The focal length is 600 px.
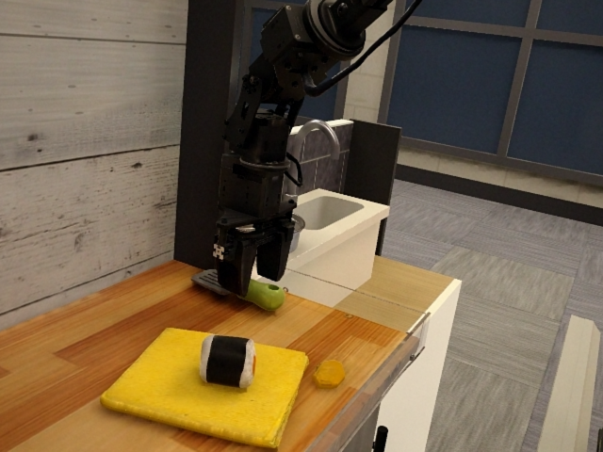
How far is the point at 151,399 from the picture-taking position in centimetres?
36.6

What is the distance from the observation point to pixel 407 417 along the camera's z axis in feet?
2.800

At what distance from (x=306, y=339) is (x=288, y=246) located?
0.093 m

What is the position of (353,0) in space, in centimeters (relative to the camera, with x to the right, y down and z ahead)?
(3.3, -14.4, 38.4)

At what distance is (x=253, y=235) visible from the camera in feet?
1.557

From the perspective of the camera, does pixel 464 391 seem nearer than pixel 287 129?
No

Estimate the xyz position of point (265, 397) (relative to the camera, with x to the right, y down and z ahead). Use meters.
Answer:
(-0.023, 0.109, 0.382)

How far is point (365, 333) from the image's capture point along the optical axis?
1.639ft

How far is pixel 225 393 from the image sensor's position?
38.2cm

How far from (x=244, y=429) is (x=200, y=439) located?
2.7 cm

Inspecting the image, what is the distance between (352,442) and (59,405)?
0.748ft

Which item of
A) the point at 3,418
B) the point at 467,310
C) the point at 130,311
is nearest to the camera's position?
the point at 3,418

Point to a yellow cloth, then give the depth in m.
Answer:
[159,379], 0.388 m

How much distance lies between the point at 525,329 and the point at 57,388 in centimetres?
180.6

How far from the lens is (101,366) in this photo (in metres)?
0.409

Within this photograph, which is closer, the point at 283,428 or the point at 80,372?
the point at 283,428

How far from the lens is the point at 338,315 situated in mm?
525

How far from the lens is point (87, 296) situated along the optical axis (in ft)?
1.655
